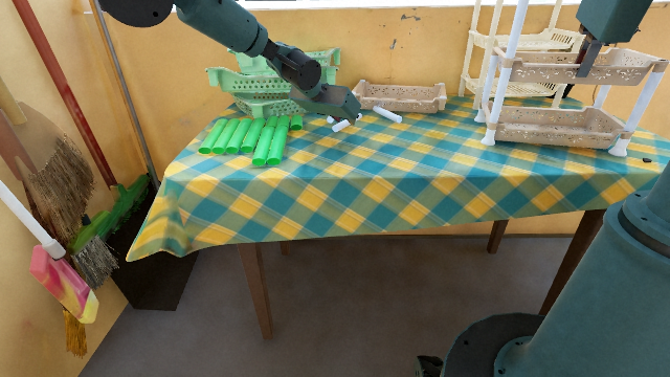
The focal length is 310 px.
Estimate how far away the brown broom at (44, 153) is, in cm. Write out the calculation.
Real size ~ 15.5 cm
Edges: (16, 168), (72, 140)
Apparent size = sqrt((72 - 16)**2 + (168 - 140)**2) = 63 px
Depth = focal length * real size / apparent size = 310 * 15.5 / 63 = 76.3 cm
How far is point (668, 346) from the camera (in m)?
0.379
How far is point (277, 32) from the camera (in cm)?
97.9
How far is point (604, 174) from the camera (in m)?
0.594
